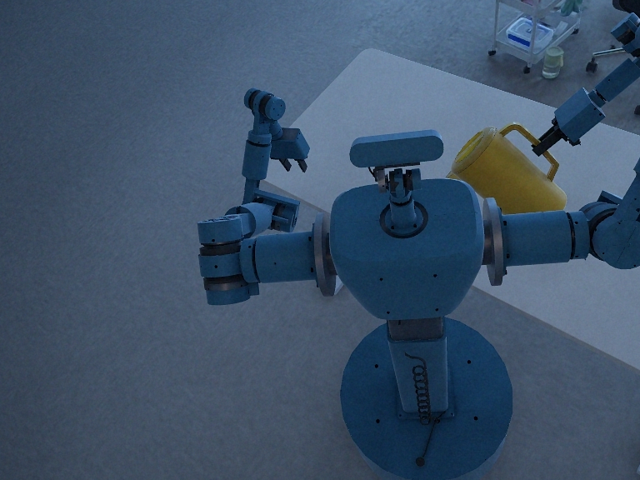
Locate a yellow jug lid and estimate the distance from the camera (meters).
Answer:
(484,139), 1.354 meters

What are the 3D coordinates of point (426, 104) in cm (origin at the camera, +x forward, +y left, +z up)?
(194.9, -36.0, 45.9)

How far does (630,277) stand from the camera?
4.833ft

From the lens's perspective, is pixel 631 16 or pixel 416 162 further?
pixel 631 16

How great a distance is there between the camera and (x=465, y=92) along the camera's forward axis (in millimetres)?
1947

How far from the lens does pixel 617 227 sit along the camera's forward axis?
1014 millimetres

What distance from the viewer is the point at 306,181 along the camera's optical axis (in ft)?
6.103

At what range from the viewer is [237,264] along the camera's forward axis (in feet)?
3.937

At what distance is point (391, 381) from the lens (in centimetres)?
192.1

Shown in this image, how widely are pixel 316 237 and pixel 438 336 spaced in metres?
0.452

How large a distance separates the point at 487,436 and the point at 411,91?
3.806 ft

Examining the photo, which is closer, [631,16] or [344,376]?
[631,16]

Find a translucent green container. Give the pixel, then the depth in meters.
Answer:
[550,67], 2.864 meters

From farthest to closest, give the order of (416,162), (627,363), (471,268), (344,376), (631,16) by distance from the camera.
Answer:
(344,376)
(627,363)
(631,16)
(471,268)
(416,162)

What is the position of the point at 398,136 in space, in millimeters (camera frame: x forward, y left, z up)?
(963, -132, 174)

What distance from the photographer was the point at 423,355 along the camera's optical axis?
4.765ft

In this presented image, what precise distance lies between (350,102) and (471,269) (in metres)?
1.115

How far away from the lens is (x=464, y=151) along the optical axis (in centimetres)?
142.4

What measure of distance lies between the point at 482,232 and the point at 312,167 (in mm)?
925
